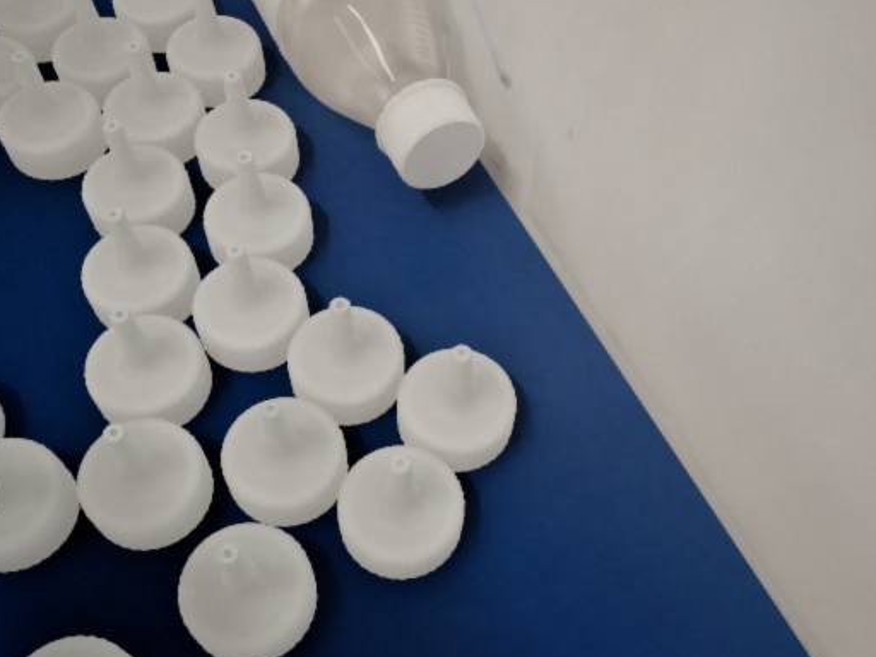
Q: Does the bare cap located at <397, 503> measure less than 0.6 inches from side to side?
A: no
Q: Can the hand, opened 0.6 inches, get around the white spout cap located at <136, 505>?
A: no
